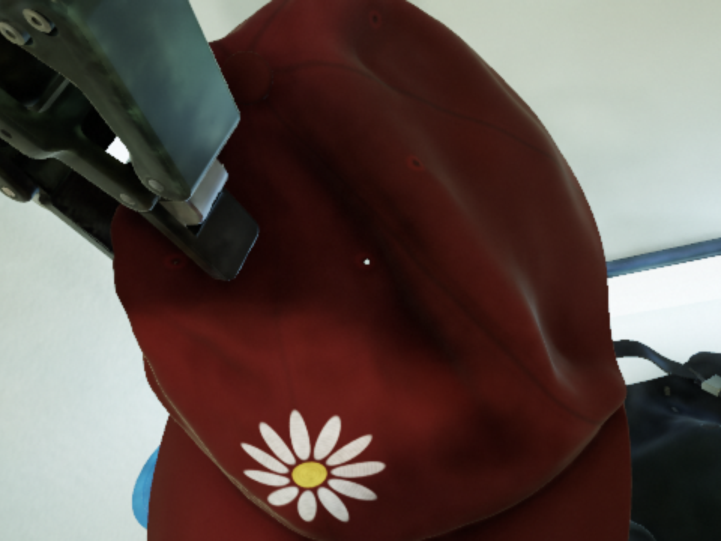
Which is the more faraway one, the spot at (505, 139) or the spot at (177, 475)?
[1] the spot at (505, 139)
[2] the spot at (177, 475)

2

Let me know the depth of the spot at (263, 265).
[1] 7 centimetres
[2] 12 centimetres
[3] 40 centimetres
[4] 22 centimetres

4

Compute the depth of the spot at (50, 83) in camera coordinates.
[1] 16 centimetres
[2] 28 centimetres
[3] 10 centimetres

1

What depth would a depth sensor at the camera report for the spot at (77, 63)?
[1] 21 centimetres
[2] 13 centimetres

2

